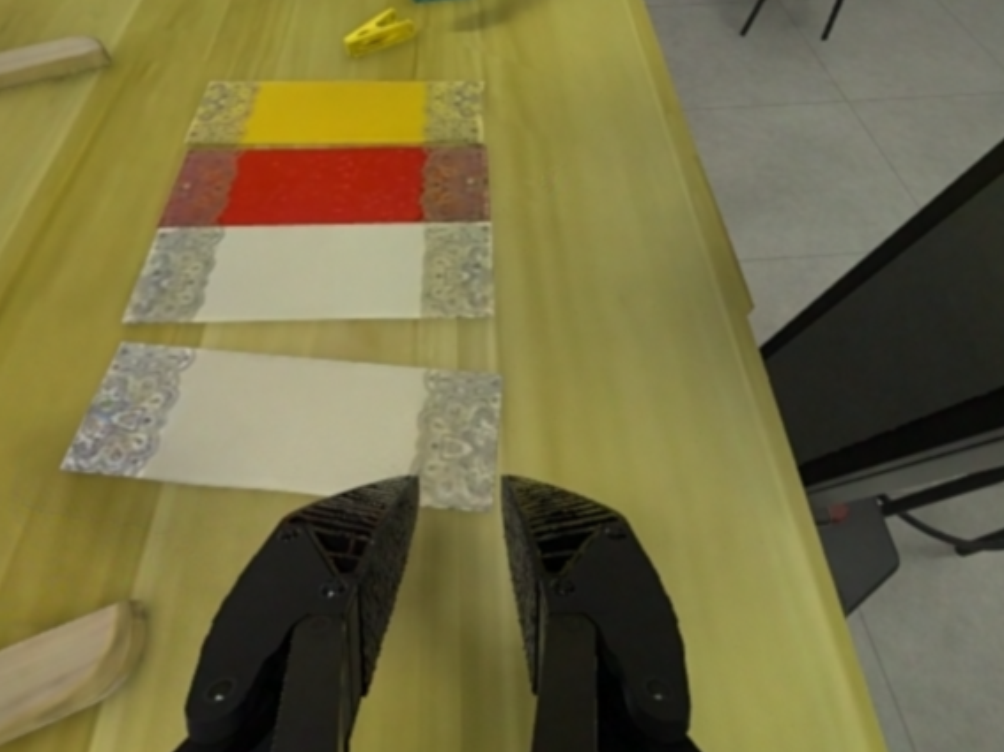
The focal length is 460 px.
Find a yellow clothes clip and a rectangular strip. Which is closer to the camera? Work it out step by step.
Yellow clothes clip: pixel (358, 45), depth ~ 35.9 cm
Rectangular strip: pixel (369, 409), depth ~ 23.1 cm
Compare the depths: 23.1 < 35.9
Closer: rectangular strip
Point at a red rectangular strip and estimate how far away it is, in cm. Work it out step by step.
Position in the image: (259, 195)
Endpoints: (172, 188), (488, 183)
Size in the image = sqrt((488 - 172)**2 + (188 - 183)**2) = 316 px
Physical size ~ 20.7 cm
Depth = focal length * physical size / size in the image = 460 * 20.7 / 316 = 30.1 cm
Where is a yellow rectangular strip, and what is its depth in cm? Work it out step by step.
Position in the image: (383, 112)
Endpoints: (196, 113), (481, 113)
Size in the image = 481 - 196 = 285 px
Physical size ~ 20.7 cm
Depth = focal length * physical size / size in the image = 460 * 20.7 / 285 = 33.4 cm
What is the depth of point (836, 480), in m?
0.38
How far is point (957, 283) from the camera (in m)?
0.28
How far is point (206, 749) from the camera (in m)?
0.06
